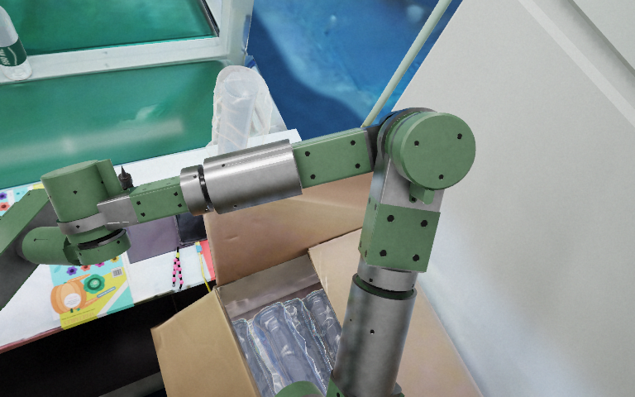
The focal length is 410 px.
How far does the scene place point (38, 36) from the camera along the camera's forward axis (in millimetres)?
1132

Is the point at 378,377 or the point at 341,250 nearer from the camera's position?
the point at 378,377

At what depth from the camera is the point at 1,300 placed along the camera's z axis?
0.46m

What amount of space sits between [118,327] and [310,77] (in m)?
1.71

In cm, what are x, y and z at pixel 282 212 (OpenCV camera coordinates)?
(-5.9, 2.3, 69.4)

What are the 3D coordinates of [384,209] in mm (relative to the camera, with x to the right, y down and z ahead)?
(61, 10, 374)

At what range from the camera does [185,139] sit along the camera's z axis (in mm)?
1095

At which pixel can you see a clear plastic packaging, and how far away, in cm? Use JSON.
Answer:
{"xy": [281, 347], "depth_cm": 89.7}

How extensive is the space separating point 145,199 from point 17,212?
242mm

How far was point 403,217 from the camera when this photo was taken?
0.38m

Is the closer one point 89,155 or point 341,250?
point 341,250

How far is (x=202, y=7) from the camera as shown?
1359 mm

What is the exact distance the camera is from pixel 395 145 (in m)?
0.34

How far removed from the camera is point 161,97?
1.14m

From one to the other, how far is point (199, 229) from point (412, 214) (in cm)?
68.8

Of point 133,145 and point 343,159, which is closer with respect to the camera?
point 343,159

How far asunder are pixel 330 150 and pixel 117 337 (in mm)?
900

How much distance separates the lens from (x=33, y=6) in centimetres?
117.5
